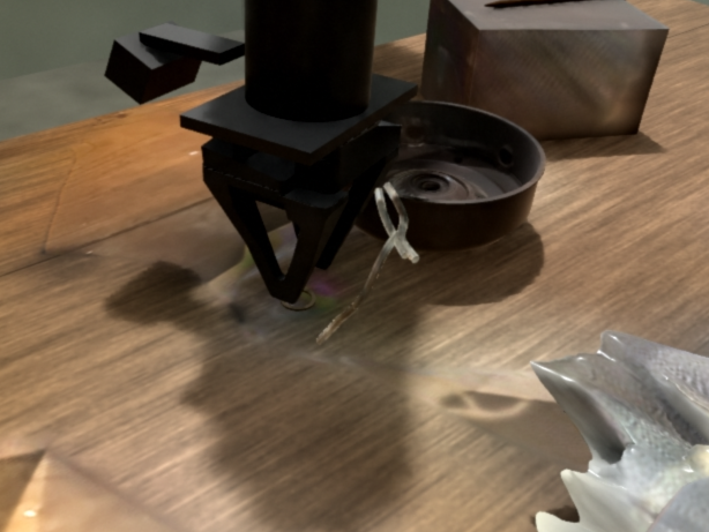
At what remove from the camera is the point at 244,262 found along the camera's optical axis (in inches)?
17.86

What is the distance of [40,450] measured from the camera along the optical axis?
336 millimetres

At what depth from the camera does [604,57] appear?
22.48 inches

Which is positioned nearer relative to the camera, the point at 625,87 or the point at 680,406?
the point at 680,406

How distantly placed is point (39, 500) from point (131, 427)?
48 mm

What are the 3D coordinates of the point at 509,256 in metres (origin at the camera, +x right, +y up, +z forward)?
(0.092, 0.005, 0.473)

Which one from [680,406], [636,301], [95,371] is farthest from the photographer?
[636,301]

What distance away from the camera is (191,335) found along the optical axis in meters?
0.400

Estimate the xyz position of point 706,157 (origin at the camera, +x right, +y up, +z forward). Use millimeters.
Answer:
(264, 81, 596)

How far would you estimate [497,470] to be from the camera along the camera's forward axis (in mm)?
340

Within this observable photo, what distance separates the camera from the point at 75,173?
1.722 ft

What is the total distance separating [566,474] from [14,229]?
346 mm

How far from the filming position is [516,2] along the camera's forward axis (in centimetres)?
57.4

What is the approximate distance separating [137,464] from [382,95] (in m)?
0.198

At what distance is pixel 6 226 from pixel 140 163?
104 mm

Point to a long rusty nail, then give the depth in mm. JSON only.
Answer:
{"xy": [535, 0], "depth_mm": 580}

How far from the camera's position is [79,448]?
1.108ft

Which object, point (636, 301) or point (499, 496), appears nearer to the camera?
point (499, 496)
